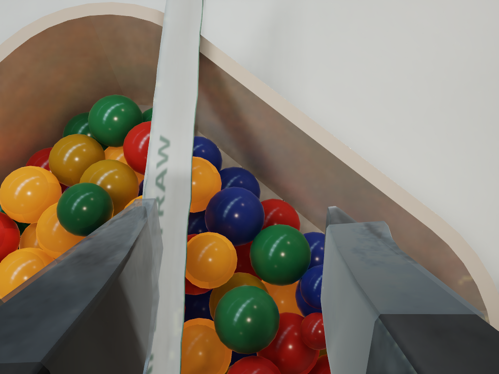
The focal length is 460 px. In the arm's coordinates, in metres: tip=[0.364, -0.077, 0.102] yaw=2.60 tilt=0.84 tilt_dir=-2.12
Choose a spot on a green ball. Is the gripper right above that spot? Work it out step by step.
Green ball: at (235, 328)
Spot straight below the gripper: (239, 272)
Offset right in the image ≈ 0.000 m
Offset up in the image ≈ -0.017 m
Image right, in the arm's axes = (cos(yaw), sin(yaw)) = (cos(2.60), sin(2.60)) = (-0.857, 0.516)
Image up, in the arm's axes = (-sin(yaw), cos(yaw)) = (-0.516, -0.857)
Move = offset right × image right + offset up × image up = 0.000 × (-0.857, 0.516) + (-0.017) × (-0.516, -0.857) = (0.009, 0.015) m
Target = tip + move = (0.364, -0.077) + (0.009, 0.015) = (0.373, -0.062) m
Length of the move = √(0.009² + 0.015²) = 0.017 m
Lined up (within 0.02 m)? 0.017 < 0.02, so yes
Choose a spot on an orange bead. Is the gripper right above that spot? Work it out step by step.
Orange bead: at (208, 253)
Spot straight below the gripper: (239, 272)
Offset right in the image ≈ -0.008 m
Offset up in the image ≈ 0.002 m
Image right, in the arm's axes = (cos(yaw), sin(yaw)) = (cos(2.60), sin(2.60)) = (-0.857, 0.516)
Image up, in the arm's axes = (-sin(yaw), cos(yaw)) = (-0.516, -0.857)
Move = offset right × image right + offset up × image up = -0.008 × (-0.857, 0.516) + 0.002 × (-0.516, -0.857) = (0.006, -0.006) m
Target = tip + move = (0.364, -0.077) + (0.006, -0.006) = (0.370, -0.083) m
Length of the move = √(0.006² + (-0.006)²) = 0.008 m
Lined up (within 0.02 m)? 0.008 < 0.02, so yes
